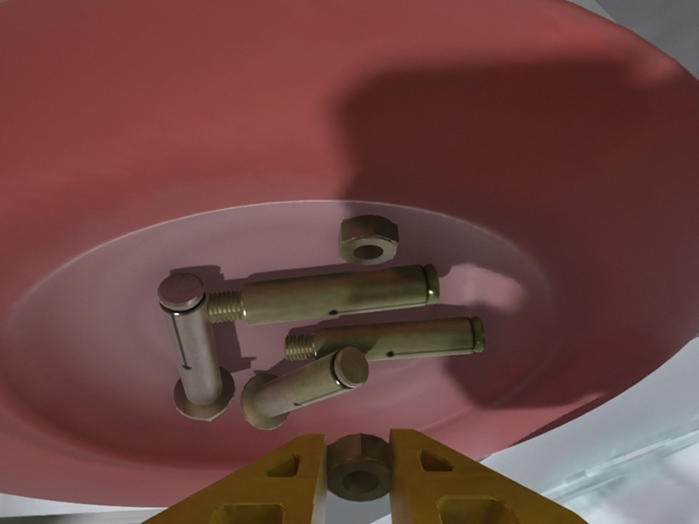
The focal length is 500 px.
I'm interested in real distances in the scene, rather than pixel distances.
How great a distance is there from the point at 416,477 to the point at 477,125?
0.056 metres

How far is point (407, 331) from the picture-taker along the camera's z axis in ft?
0.488

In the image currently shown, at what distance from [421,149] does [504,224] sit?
0.028 meters

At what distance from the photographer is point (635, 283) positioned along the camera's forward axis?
0.378ft

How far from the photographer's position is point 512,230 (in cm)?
9.5

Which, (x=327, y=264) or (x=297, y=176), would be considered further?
(x=327, y=264)

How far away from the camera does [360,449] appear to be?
0.094 meters

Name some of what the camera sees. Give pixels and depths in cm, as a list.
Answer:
- gold anchor bolt (256,298): 12.5 cm
- metal bolt (189,341): 12.9 cm
- dark metal nut (371,469): 9.5 cm

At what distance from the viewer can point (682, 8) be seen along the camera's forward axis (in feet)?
0.490

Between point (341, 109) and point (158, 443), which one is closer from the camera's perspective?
point (341, 109)

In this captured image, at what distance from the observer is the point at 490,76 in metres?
0.064

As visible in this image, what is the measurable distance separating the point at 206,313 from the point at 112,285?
0.023 meters

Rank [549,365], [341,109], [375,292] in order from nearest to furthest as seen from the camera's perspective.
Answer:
[341,109], [375,292], [549,365]

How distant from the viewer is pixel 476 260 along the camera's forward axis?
131 mm

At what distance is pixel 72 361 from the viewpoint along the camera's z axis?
13.8cm

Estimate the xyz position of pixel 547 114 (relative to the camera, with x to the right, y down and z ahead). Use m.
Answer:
(0.028, -0.021, 0.071)

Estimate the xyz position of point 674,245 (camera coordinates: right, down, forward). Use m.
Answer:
(0.067, -0.003, 0.103)

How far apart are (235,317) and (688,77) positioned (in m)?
0.104
